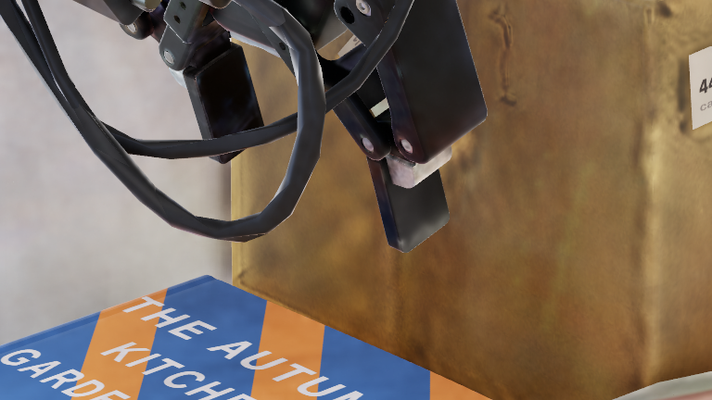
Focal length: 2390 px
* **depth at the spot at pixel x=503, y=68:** 78.0 cm
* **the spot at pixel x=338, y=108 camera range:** 72.1 cm
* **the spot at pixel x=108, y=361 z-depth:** 79.2 cm
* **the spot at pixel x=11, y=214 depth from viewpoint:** 85.9 cm
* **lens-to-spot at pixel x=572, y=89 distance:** 75.6 cm
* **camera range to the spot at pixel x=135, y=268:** 90.5 cm
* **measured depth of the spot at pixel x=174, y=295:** 84.4 cm
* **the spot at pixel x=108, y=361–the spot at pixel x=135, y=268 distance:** 11.7 cm
